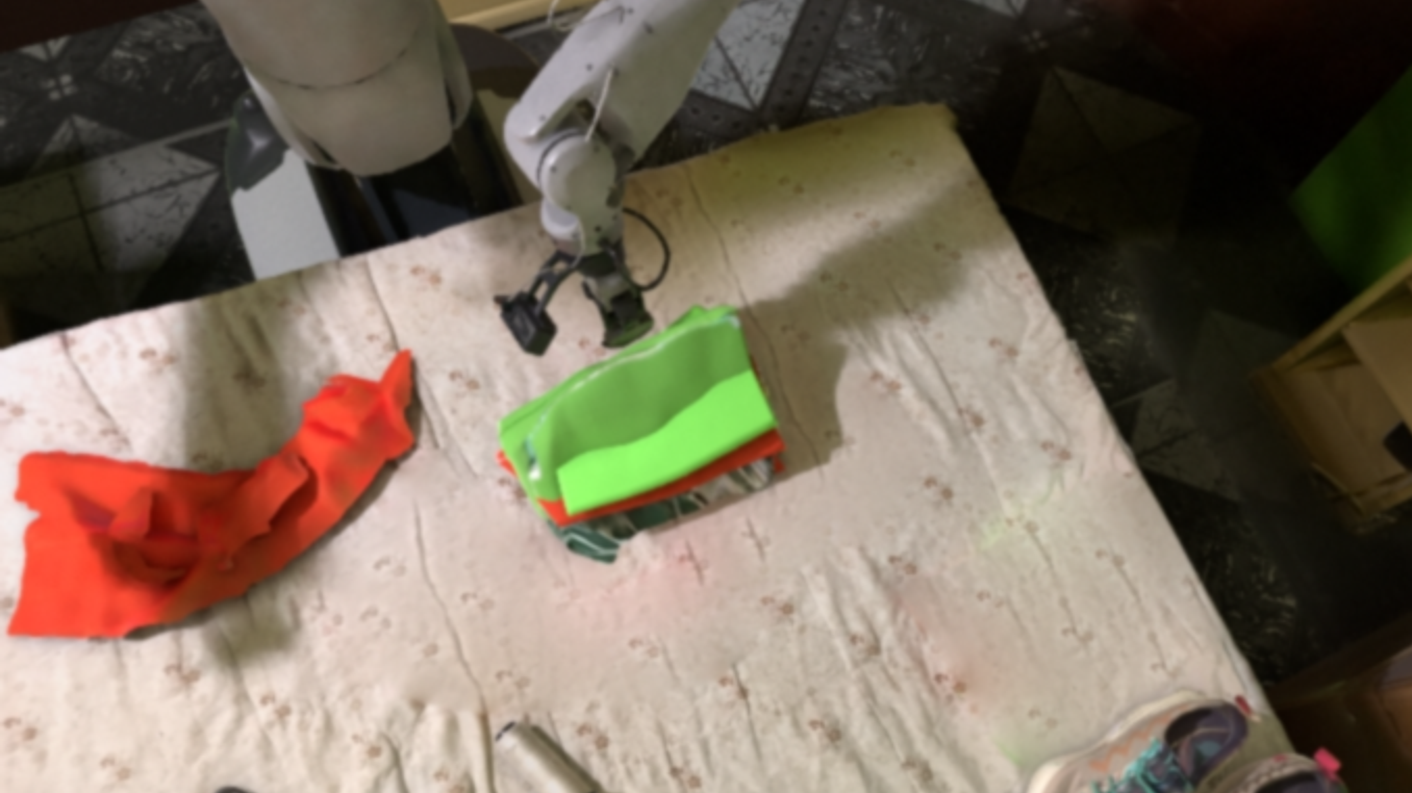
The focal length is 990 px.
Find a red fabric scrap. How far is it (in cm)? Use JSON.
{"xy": [221, 525], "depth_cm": 110.8}
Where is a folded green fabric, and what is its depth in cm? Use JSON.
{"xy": [669, 384], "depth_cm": 109.9}
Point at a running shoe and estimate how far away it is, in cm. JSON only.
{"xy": [1079, 791], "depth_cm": 107.2}
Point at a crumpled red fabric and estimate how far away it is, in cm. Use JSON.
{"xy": [96, 488], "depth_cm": 113.2}
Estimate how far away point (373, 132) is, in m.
1.178
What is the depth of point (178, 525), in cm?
113.0
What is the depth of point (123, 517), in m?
1.102
